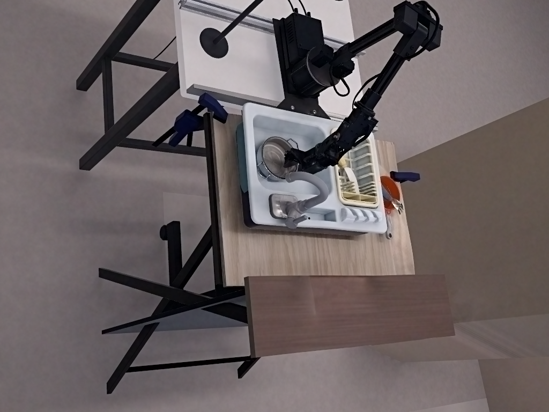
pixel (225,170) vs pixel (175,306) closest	Pixel (225,170)
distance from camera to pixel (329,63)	135 cm
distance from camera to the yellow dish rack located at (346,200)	135 cm
